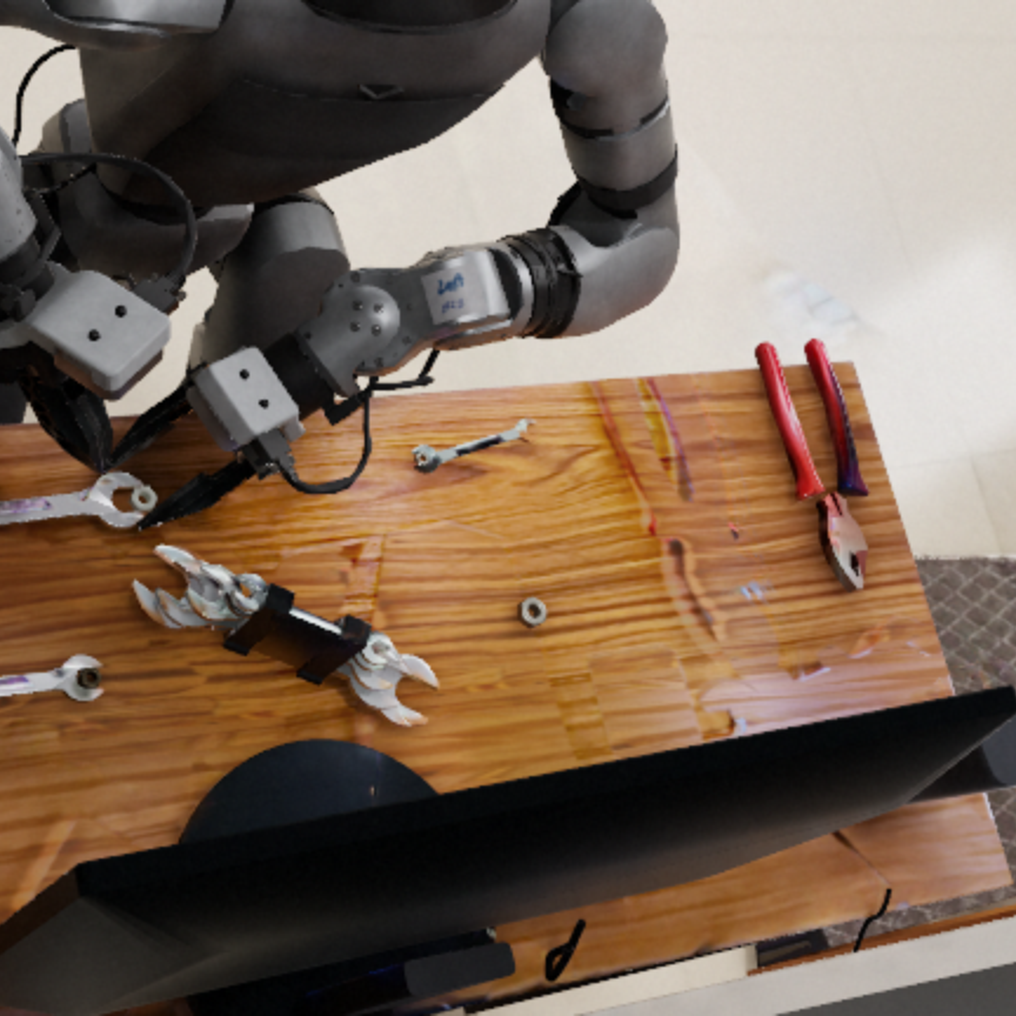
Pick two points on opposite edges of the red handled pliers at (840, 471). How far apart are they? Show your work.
True size ~ 16.6 cm
Edge pixels: (833, 369), (850, 592)
Size in the image = sqrt((850 - 833)**2 + (592 - 369)**2) = 224 px
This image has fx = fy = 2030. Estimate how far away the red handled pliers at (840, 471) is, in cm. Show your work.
Distance = focal length * true size / size in the image = 2030 * 16.6 / 224 = 150.4 cm
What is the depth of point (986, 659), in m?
2.44
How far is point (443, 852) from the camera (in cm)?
86.5
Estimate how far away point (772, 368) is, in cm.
144.2
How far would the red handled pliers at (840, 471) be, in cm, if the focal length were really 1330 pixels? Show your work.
Distance = focal length * true size / size in the image = 1330 * 16.6 / 224 = 98.6 cm
